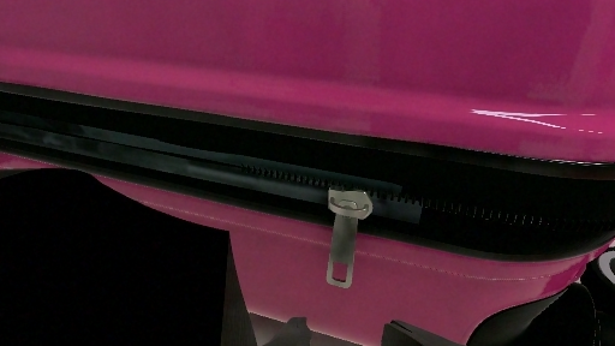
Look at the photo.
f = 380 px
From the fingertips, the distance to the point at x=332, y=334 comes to nine centimetres.
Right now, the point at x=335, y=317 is seven centimetres from the gripper tips.
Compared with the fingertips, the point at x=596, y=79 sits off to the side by six centimetres to the right.
